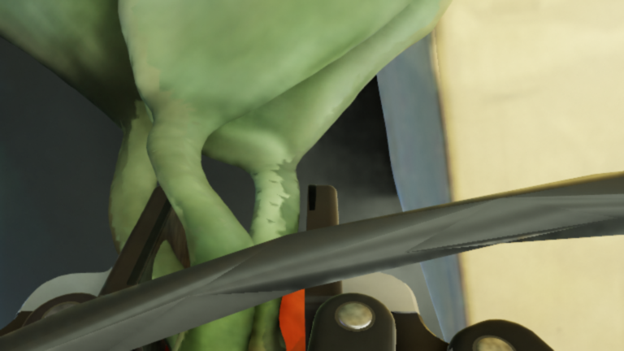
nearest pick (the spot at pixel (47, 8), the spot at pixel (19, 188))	The spot at pixel (47, 8).
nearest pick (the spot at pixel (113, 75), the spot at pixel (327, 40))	The spot at pixel (327, 40).
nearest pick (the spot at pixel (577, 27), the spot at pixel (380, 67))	The spot at pixel (380, 67).
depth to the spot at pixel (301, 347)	10.7 cm.
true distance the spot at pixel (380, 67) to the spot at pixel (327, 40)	2.8 cm.
